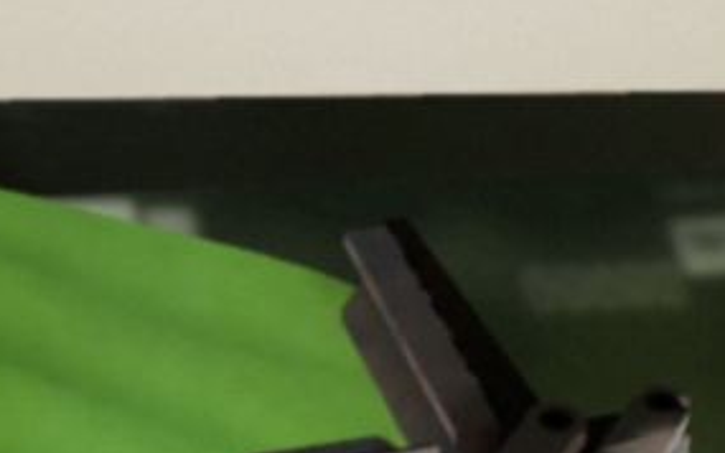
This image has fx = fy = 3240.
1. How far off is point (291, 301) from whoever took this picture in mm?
Its depth is about 640 mm.
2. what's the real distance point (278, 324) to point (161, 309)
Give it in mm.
My estimate is 23 mm.
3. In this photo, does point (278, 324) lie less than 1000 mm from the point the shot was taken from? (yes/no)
Yes.
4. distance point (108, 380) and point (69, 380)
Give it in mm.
It's about 8 mm.
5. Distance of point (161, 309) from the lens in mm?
I'd say 635 mm.
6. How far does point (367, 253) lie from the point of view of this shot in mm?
I'd estimate 567 mm.
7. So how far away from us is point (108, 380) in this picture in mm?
618 mm.
